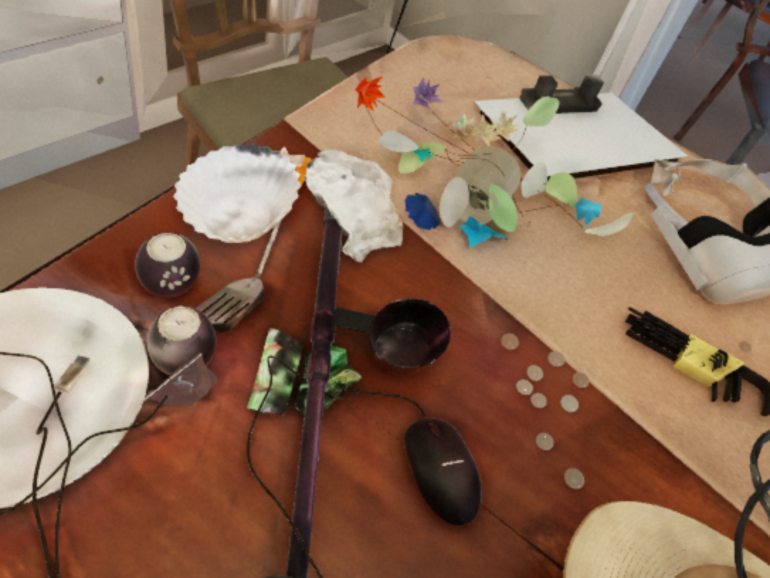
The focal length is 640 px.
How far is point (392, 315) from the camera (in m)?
0.729
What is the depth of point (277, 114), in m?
1.499
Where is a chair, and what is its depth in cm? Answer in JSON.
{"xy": [237, 122], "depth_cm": 145.0}
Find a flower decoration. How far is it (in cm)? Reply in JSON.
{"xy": [489, 179], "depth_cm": 84.7}
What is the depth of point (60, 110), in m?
1.727
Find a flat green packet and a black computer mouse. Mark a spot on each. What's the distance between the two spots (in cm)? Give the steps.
Flat green packet: at (277, 341), depth ≈ 69.1 cm
Black computer mouse: at (451, 475), depth ≈ 60.9 cm
Difference in the image plane ≈ 21.4 cm
Depth difference = 69.1 - 60.9 = 8.2 cm
Distance = sqrt(difference in the image plane^2 + depth difference^2) = sqrt(21.4^2 + 8.2^2) = 22.9 cm
